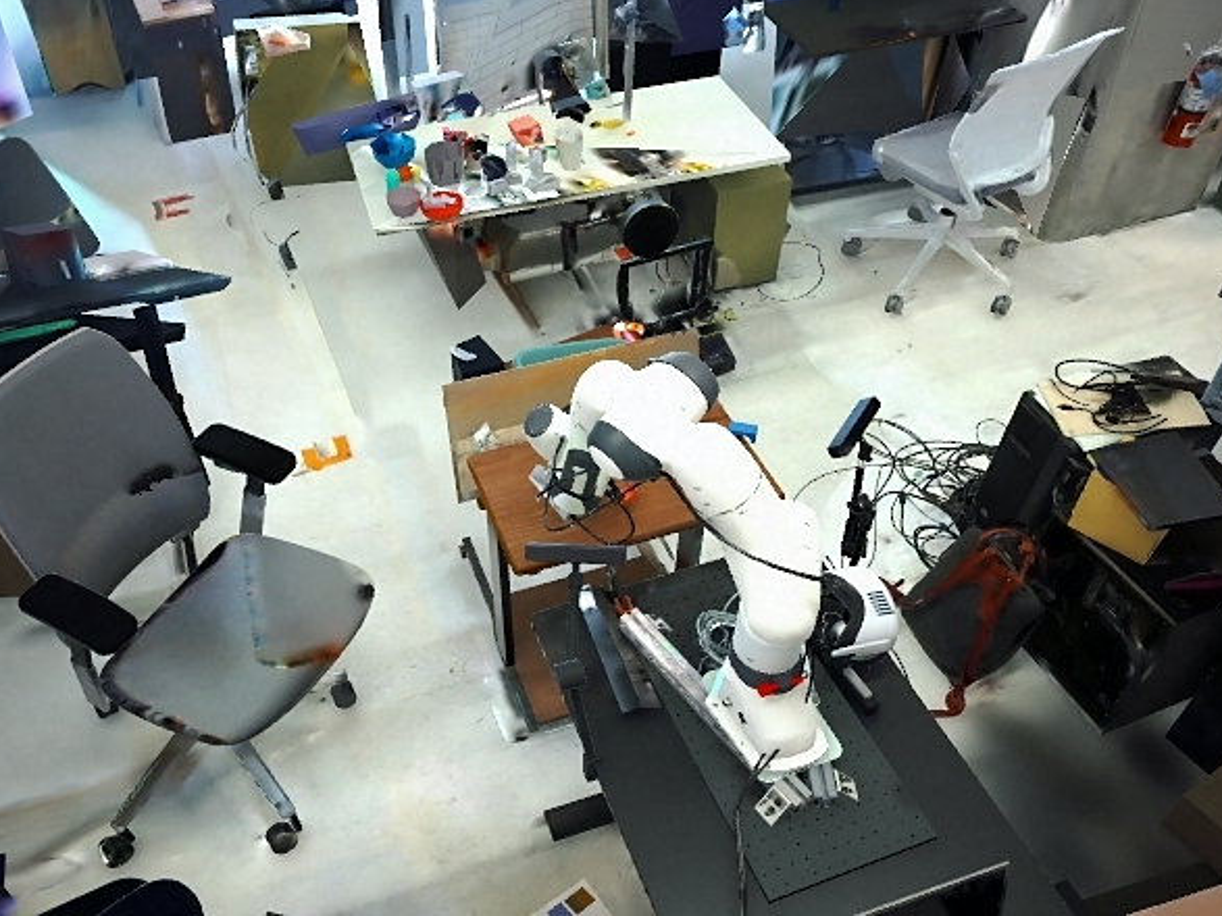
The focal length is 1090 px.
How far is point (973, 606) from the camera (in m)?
2.713
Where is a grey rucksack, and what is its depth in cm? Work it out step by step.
Position in the image: (954, 629)
Endpoints: (916, 640), (1050, 587)
Size in pixels = √((1050 - 916)² + (640 - 587)²) = 144 px
Real size ≈ 36.2 cm
Depth = focal length · real size / size in pixels = 1090 · 36.2 / 144 = 274.0 cm
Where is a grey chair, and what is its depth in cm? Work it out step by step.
Position in the image: (96, 502)
Endpoints: (97, 331), (284, 853)
Size in pixels = √((284 - 97)² + (853 - 331)²) = 554 px
Real size ≈ 125.7 cm
Depth = focal length · real size / size in pixels = 1090 · 125.7 / 554 = 247.3 cm
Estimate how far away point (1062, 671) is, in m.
2.739
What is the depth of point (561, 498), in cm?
193.6
